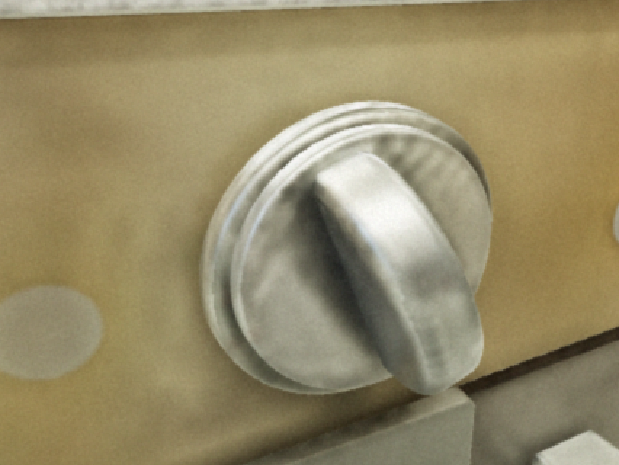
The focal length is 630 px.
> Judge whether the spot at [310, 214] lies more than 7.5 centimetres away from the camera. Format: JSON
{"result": true}
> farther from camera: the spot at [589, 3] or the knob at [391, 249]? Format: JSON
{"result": "spot at [589, 3]"}
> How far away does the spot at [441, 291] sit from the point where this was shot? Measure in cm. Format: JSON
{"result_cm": 8.6}
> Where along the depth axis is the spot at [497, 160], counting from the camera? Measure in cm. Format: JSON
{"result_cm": 12.7}
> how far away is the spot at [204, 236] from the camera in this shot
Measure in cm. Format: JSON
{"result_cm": 10.6}
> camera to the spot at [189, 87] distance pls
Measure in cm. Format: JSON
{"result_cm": 9.7}
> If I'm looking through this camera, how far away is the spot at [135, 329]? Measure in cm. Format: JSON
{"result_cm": 10.7}
